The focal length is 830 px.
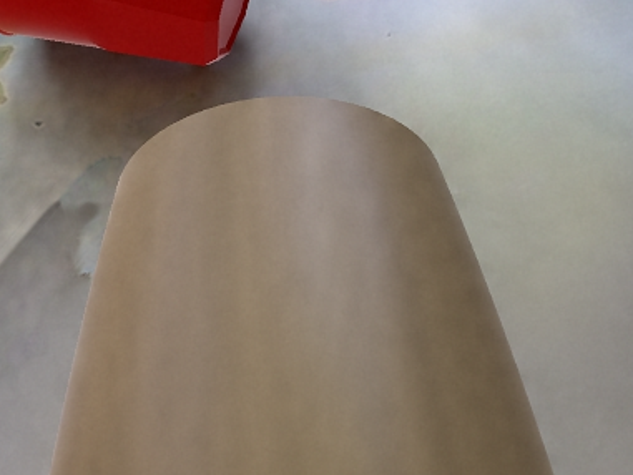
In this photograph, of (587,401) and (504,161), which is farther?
(504,161)

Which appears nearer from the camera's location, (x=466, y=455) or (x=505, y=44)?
(x=466, y=455)

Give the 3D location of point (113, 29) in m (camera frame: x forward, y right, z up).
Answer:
(0.234, -0.057, 0.058)

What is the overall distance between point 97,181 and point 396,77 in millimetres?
96

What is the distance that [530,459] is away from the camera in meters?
0.091

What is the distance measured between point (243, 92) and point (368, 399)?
18.6 centimetres

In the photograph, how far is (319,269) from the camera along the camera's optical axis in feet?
0.305

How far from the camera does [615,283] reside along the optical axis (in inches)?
8.85

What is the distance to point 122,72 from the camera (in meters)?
0.261

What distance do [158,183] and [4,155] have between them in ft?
0.513

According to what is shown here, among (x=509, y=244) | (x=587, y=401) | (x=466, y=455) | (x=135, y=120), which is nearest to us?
(x=466, y=455)

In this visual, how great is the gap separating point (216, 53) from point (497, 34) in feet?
0.295

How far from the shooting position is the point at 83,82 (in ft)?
0.850

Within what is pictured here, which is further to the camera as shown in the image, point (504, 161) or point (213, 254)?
point (504, 161)

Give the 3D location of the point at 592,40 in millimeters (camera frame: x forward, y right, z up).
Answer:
(265, 86, 61)

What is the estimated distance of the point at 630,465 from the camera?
202 mm

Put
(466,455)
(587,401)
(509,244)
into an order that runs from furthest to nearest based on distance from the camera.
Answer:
(509,244) → (587,401) → (466,455)

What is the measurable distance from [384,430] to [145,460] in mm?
24

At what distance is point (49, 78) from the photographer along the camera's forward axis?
260 mm

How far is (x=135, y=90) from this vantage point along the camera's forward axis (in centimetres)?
25.7

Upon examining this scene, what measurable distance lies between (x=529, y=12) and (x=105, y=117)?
138mm

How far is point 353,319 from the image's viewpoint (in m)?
0.089

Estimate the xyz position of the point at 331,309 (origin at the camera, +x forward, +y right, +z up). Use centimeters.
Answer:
(9.0, 0.2, -0.8)
